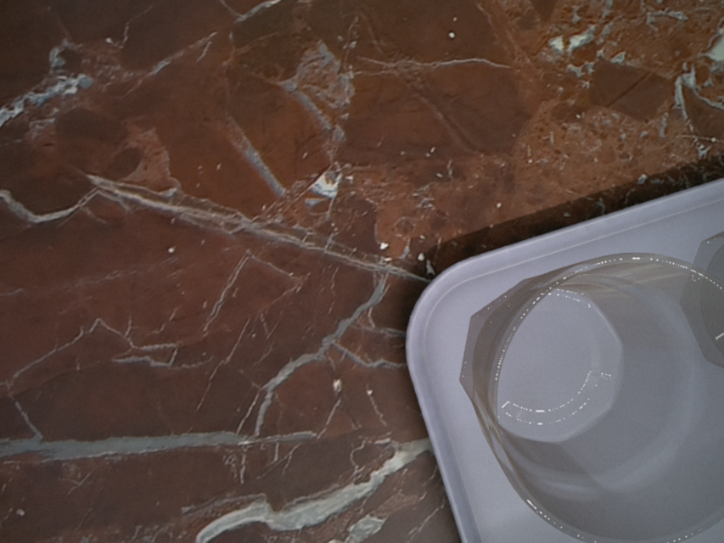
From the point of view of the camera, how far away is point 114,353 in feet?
0.996

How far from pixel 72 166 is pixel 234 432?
121 mm

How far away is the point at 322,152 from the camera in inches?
12.15

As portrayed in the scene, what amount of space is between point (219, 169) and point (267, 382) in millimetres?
86

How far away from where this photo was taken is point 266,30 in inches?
12.07

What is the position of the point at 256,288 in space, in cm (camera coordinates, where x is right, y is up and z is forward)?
(-4.1, -0.7, 30.7)

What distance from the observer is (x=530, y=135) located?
315mm

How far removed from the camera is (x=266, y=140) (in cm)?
30.7

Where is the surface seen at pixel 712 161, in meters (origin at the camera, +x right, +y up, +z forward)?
(0.141, 0.044, 0.320)

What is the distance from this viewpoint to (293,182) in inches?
12.12

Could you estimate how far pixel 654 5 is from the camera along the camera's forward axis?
31.8cm

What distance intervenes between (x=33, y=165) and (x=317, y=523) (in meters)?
0.179

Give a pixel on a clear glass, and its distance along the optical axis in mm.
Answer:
[652,383], 282 mm

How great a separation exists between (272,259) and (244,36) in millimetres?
88

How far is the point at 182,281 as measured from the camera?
30.5cm
